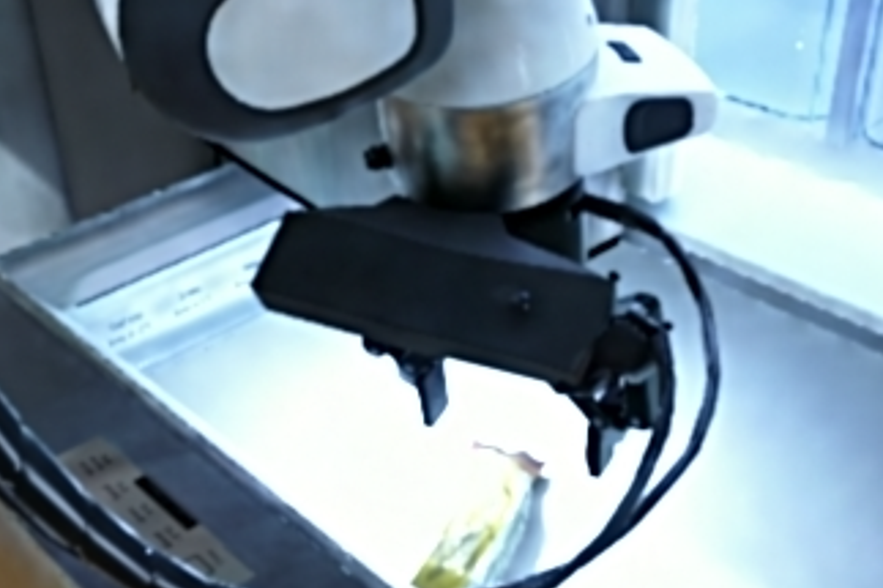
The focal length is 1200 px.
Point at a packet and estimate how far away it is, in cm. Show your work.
Pixel: (490, 512)
Edges: (451, 512), (516, 541)
Size in pixels = √((516 − 451)² + (541 − 512)²) = 71 px
Actual size ≈ 4.5 cm
Distance from the camera = focal length × actual size / size in pixels = 1200 × 4.5 / 71 = 76.1 cm
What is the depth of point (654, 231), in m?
0.47
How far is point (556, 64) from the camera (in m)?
0.43
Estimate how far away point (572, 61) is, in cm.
43.9
